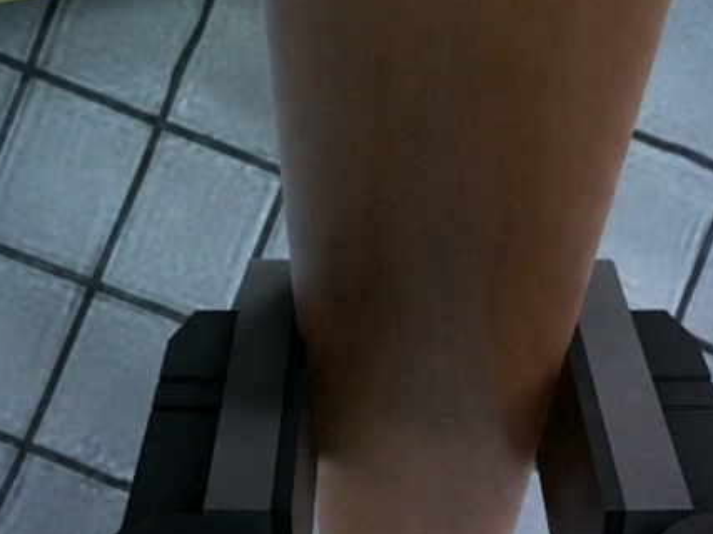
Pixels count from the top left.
distance from camera to the spot at pixel <421, 289> = 8.7 cm
nearest to cam (the spot at pixel <316, 423>|the spot at pixel <179, 15>) = the spot at pixel <316, 423>
the spot at pixel <710, 493> depth (from camera) = 10.0 cm
distance the spot at pixel <269, 521> to the spot at pixel <433, 246> = 2.6 cm
true distance the spot at pixel <179, 15> to the spot at pixel <316, 423> = 23.3 cm
